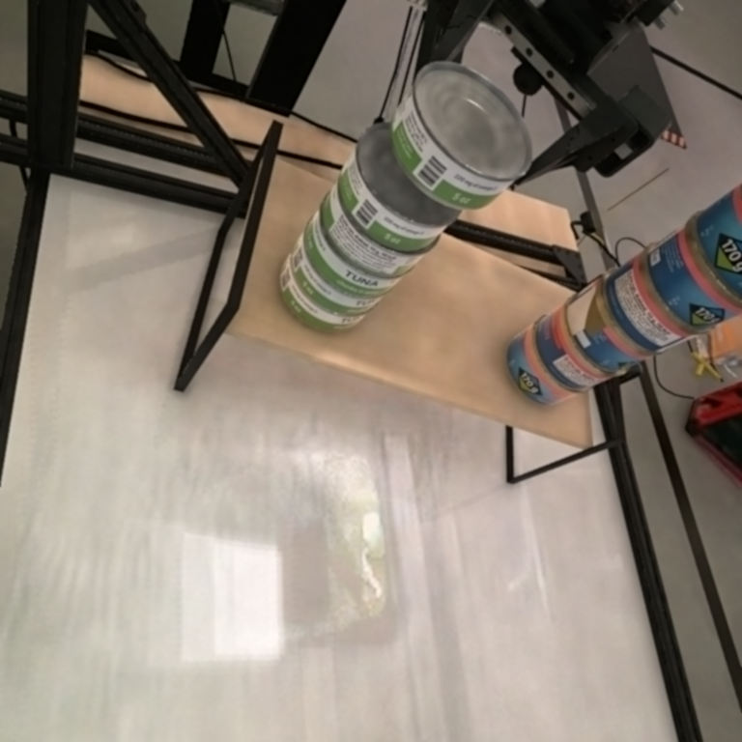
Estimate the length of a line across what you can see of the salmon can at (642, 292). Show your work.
True span: about 7.8 cm
Endpoints: (623, 263), (677, 343)
Apparent span = sqrt((677 - 623)^2 + (343 - 263)^2) = 97 px
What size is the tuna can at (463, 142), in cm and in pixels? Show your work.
True span: about 7.9 cm
Endpoints: (409, 88), (508, 187)
Apparent span = sqrt((508 - 409)^2 + (187 - 88)^2) = 140 px
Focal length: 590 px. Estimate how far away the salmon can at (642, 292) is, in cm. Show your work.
Distance = focal length * true span / apparent span = 590 * 7.8 / 97 = 47.4 cm
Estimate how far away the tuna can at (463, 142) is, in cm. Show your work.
Distance = focal length * true span / apparent span = 590 * 7.9 / 140 = 33.3 cm
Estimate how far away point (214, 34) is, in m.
1.58
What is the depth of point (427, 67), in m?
0.35
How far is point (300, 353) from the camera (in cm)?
49.8
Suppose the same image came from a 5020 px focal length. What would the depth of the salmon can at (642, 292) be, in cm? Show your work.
Distance = focal length * true span / apparent span = 5020 * 7.8 / 97 = 403.7 cm
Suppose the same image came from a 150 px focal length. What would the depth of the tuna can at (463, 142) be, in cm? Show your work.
Distance = focal length * true span / apparent span = 150 * 7.9 / 140 = 8.5 cm
